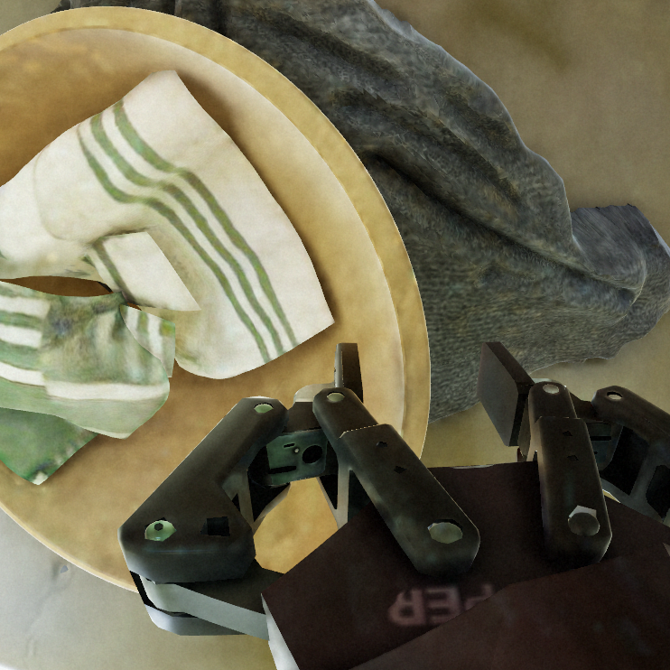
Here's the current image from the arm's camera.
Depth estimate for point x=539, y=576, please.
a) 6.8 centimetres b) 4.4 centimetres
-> a)
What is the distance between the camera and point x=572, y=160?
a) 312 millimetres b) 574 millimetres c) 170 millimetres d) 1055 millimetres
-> a)
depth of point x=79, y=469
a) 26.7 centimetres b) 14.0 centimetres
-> a)
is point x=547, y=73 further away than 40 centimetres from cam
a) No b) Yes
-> a)
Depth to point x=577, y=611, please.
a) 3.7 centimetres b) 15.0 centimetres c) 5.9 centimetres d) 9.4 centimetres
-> a)
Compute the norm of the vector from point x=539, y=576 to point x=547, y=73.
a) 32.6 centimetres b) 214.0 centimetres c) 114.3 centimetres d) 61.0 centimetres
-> a)
